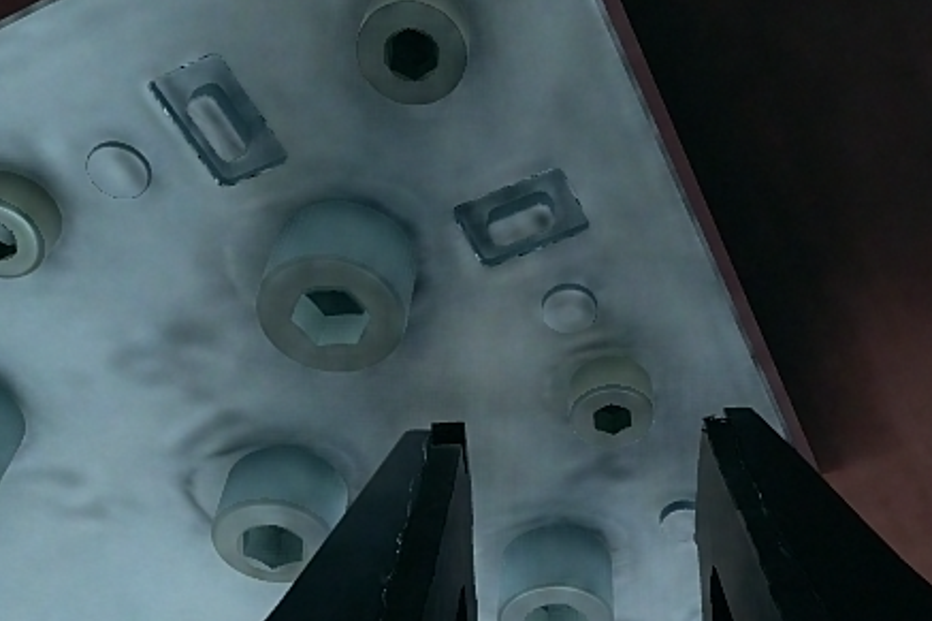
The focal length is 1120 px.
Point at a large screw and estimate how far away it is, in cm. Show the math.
Pixel: (566, 568)
Edges: (499, 591), (613, 591)
Size in pixels = 613 - 499 = 114 px
Real size: about 1.2 cm
Distance = focal length * real size / size in pixels = 1120 * 1.2 / 114 = 11.8 cm
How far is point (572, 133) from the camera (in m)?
0.092
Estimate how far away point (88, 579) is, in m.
0.127
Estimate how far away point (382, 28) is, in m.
0.082
